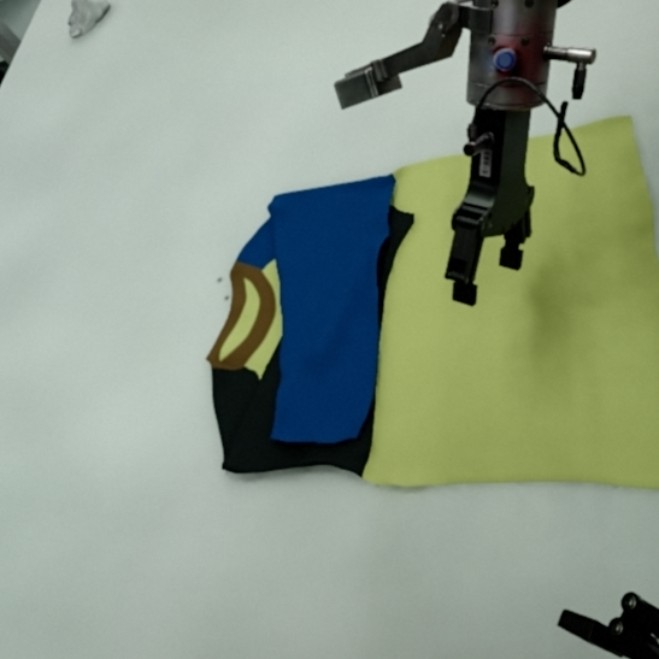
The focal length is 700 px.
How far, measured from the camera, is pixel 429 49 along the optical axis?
1.669 ft

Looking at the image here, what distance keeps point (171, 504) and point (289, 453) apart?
0.136m

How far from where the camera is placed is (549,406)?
1.892 feet

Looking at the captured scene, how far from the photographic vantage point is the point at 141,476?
717mm

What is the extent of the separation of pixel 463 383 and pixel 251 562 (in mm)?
245

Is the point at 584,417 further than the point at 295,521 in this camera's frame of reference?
No

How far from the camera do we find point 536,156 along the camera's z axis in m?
0.709

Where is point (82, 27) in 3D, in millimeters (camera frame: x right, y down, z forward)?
(-447, -548, 1254)

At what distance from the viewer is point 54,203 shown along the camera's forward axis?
3.389ft

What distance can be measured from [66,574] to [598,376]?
53.6 centimetres

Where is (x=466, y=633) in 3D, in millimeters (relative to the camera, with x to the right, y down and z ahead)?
(102, 226, 522)

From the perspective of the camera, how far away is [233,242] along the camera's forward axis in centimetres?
83.3

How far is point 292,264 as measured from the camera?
0.763 metres

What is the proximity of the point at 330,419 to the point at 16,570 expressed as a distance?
0.371m

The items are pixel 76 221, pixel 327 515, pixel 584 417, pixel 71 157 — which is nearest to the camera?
pixel 584 417

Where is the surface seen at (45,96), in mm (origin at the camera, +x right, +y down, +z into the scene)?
(-496, -406, 1211)

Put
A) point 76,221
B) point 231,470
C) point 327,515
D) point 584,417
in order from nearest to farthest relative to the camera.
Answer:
point 584,417, point 327,515, point 231,470, point 76,221

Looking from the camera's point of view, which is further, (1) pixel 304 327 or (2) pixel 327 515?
(1) pixel 304 327

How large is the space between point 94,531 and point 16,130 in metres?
0.791

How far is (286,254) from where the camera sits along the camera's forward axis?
2.540 feet

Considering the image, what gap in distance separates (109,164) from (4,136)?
308 millimetres

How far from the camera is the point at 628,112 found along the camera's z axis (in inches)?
27.27

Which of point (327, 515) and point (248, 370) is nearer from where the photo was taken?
point (327, 515)
